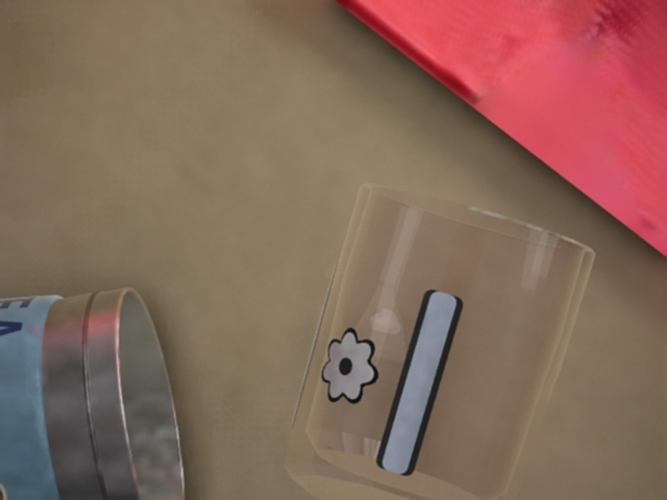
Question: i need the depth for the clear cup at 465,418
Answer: 34 centimetres.

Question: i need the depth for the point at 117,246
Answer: 41 centimetres.

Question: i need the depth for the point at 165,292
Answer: 41 centimetres.

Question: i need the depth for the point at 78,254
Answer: 41 centimetres.

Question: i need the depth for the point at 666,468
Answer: 41 centimetres.

